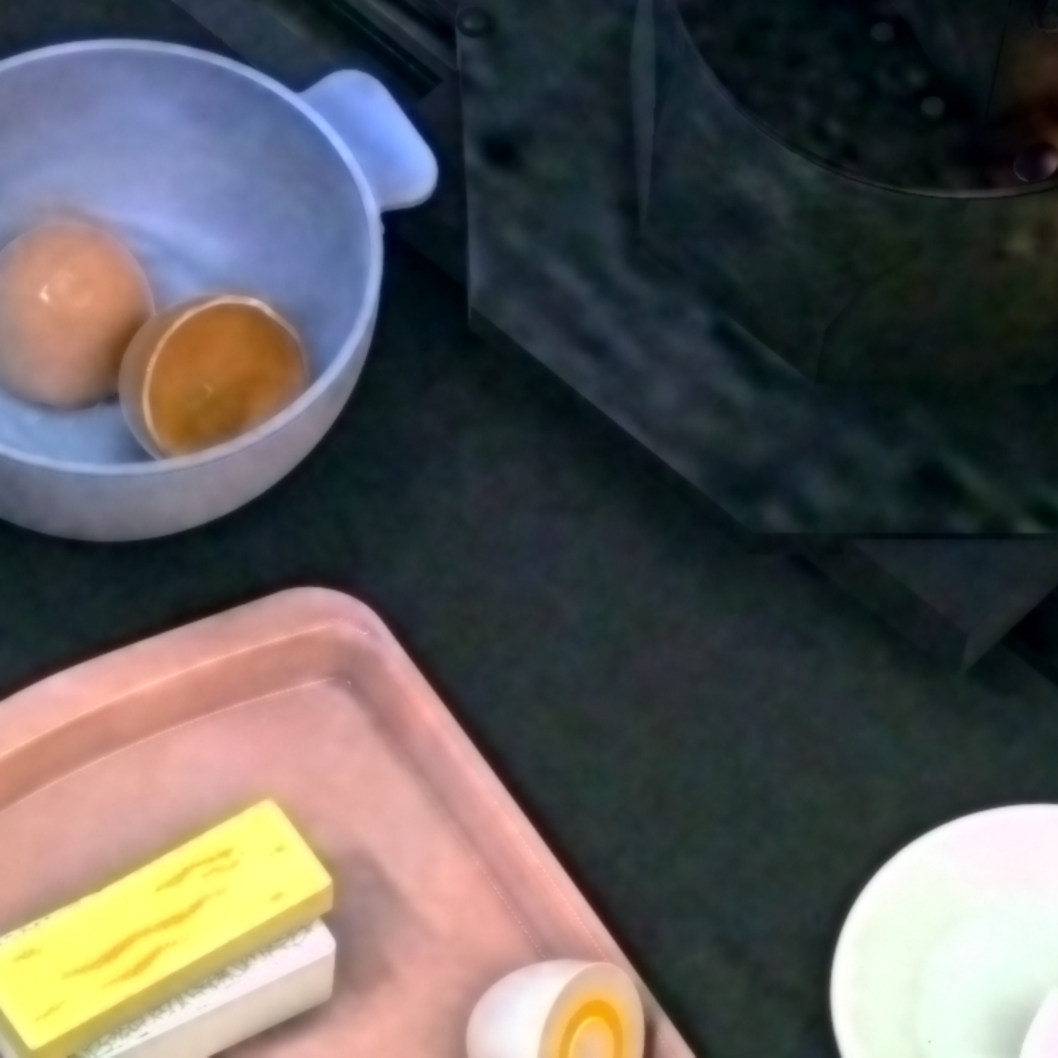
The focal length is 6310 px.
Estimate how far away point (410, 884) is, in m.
1.367
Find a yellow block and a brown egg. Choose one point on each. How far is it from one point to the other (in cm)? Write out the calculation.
Yellow block: at (143, 963), depth ≈ 131.4 cm
Brown egg: at (84, 324), depth ≈ 142.1 cm
Offset in the image plane ≈ 13.1 cm
Depth offset = 142.1 − 131.4 = 10.7 cm
Straight-line distance = √(offset in the image plane² + depth offset²) = √(13.1² + 10.7²) = 16.9 cm
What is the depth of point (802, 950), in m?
1.365
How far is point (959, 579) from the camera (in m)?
1.383
